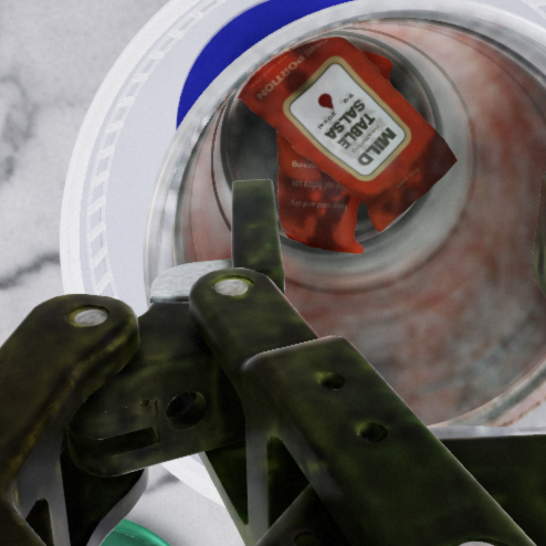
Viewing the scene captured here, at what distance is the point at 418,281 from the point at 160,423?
0.152 metres

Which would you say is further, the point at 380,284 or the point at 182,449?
the point at 380,284

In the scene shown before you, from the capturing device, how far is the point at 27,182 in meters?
0.303

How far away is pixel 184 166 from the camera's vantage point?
17.6 cm

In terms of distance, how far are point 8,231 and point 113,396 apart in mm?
203

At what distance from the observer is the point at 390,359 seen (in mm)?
234

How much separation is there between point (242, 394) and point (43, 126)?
8.27 inches

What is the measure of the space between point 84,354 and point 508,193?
154 mm

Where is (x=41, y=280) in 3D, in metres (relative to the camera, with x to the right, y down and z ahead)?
(-0.077, 0.002, 0.314)

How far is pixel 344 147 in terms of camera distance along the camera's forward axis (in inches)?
10.58

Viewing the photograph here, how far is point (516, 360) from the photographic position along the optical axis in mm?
210

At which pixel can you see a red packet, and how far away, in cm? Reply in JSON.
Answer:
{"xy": [319, 121], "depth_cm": 26.6}

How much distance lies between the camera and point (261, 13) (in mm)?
276

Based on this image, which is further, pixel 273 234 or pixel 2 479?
pixel 273 234

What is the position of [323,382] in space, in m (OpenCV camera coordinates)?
(0.005, 0.011, 0.099)

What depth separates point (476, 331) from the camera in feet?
0.748

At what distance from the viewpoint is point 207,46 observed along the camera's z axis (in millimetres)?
278

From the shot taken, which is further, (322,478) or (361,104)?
(361,104)
